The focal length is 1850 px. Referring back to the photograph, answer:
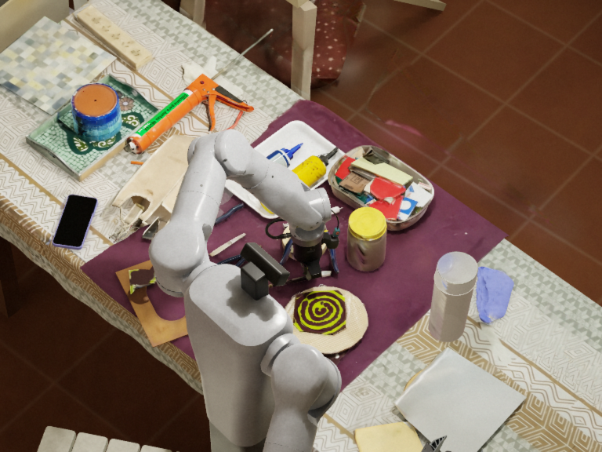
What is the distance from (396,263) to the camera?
4433 mm

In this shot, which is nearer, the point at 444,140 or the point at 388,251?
the point at 388,251

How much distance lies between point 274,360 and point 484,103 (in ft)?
7.663

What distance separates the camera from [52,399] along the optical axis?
200.04 inches

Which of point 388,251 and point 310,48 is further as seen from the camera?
point 310,48

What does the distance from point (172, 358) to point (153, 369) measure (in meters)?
0.775

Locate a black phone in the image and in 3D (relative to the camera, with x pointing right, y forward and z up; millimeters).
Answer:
(78, 220), at (-542, 4503, 12)

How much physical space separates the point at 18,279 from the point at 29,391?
1.291ft

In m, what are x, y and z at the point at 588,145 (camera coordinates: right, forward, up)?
(0.880, 5.661, 0.246)

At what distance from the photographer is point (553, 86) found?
5.816 metres

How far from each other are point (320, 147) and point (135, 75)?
1.788 feet

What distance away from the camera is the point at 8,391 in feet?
16.723

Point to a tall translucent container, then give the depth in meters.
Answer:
(444, 304), 4.177 meters

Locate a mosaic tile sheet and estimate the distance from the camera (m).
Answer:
[48,45], 4.884 m

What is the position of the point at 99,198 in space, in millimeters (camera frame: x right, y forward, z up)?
(-496, 4561, 67)

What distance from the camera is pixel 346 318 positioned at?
431.5cm

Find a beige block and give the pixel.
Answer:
(126, 49)

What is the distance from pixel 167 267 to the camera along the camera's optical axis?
3.745 metres

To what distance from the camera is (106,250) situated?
4458 mm

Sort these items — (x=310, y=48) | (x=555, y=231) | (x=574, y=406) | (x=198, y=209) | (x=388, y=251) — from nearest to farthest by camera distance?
(x=198, y=209), (x=574, y=406), (x=388, y=251), (x=310, y=48), (x=555, y=231)

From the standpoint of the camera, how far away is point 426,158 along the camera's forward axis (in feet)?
18.463

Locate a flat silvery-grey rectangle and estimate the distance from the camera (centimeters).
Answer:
(469, 401), 417.3 centimeters
